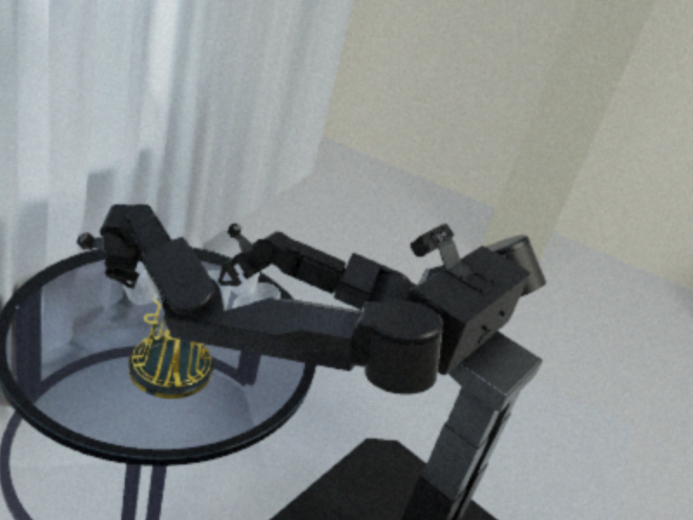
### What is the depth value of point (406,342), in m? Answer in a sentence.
The range from the camera to point (406,342) is 1.07 meters.

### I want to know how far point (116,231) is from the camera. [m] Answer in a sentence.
From the viewpoint of this photo, point (116,231) is 1.35 meters away.

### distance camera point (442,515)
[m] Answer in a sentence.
The camera's distance to point (442,515) comes out to 1.39 meters.

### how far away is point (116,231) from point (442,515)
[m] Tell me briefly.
Straight-line distance, point (442,515) to point (116,231): 0.84 meters.

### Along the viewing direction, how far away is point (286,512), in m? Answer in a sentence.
The camera's distance to point (286,512) comes out to 1.67 meters.

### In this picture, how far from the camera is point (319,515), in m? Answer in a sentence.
From where the picture was taken, point (319,515) is about 1.68 meters away.

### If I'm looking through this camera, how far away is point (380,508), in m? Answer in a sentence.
Relative to the camera, point (380,508) sits at a depth of 1.74 meters.

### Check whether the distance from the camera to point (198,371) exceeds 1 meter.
yes

